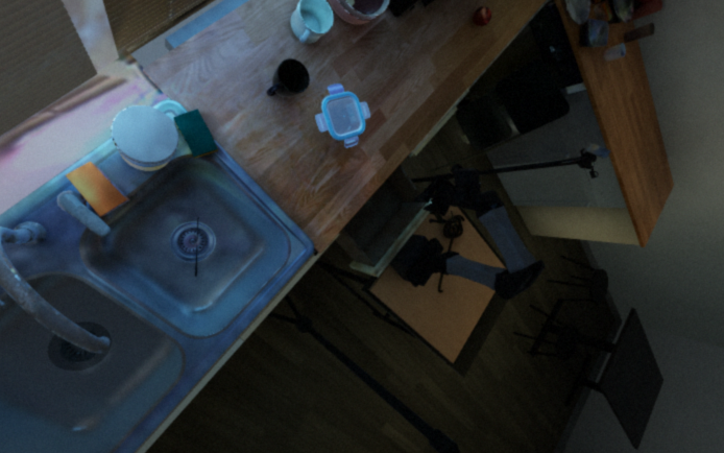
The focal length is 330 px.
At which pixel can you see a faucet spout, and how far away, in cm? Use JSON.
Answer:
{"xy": [86, 340], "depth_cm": 52.9}

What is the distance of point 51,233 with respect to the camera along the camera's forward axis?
70.0 centimetres

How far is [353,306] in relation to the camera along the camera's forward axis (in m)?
2.196

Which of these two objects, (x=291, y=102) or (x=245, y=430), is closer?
(x=291, y=102)

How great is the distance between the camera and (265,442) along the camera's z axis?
1944 mm

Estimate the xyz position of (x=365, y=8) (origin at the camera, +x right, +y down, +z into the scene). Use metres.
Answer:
(0.011, -0.660, 1.005)

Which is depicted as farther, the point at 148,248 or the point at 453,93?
the point at 453,93

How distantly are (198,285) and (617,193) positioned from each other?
254.6 cm

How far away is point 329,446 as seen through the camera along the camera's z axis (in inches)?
85.64

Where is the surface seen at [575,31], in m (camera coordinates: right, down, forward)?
(1.108, -1.009, 1.710)

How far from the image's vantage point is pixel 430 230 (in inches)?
57.25

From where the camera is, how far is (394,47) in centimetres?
113.2

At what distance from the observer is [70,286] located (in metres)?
0.868

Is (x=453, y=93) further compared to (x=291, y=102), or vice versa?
(x=453, y=93)

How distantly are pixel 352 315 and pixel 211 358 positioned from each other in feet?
4.553

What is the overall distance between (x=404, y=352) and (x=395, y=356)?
0.079 m

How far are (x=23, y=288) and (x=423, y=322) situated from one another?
1.276 metres

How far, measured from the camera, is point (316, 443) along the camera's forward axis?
6.970 feet
